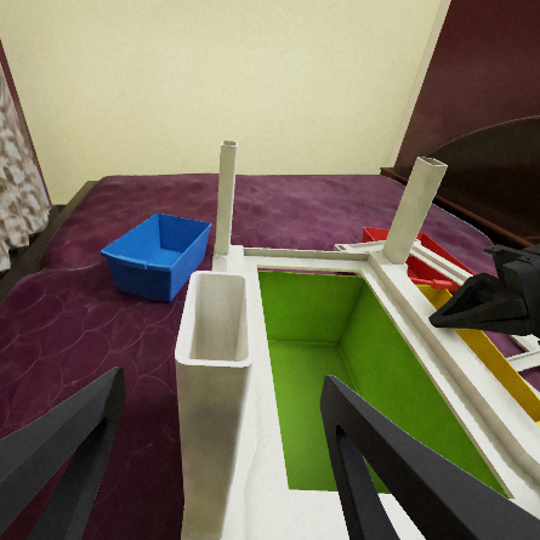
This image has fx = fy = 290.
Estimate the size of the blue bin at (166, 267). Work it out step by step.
Real size ≈ 32.0 cm
Edges: (108, 246), (200, 264)
Size in the image = √((200 − 108)² + (264 − 246)²) = 94 px
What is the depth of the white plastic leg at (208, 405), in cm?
8.1
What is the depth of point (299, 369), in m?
0.480
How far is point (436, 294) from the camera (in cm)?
78.4
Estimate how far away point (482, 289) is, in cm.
31.8
